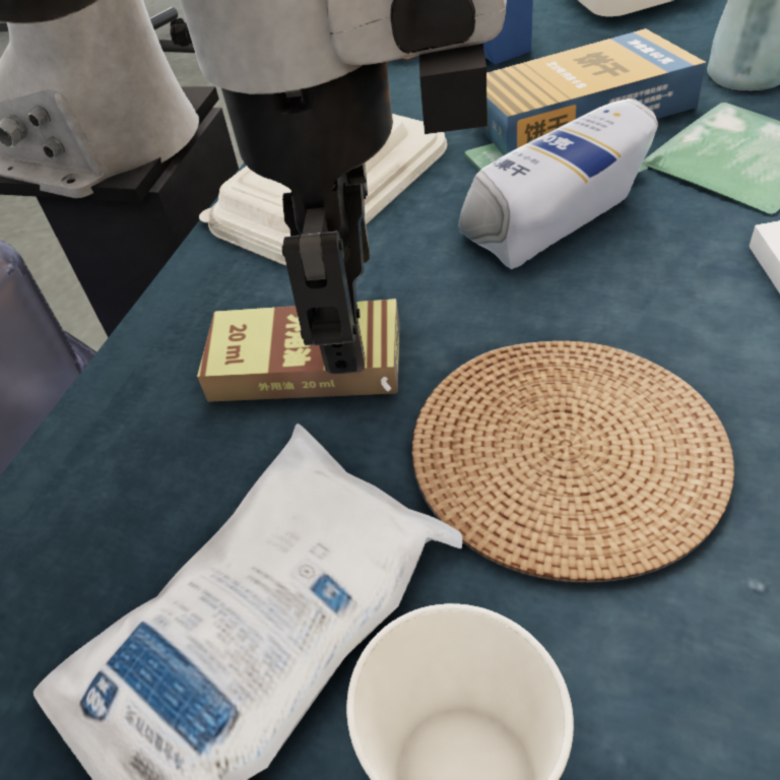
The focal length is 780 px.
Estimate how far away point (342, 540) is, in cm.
36.9
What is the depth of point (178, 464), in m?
0.461
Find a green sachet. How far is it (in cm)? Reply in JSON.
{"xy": [734, 148], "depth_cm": 53.9}
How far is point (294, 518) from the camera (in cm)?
38.4
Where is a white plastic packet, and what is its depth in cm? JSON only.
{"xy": [359, 549], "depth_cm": 36.7}
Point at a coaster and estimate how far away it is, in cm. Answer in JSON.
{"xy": [557, 438], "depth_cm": 41.1}
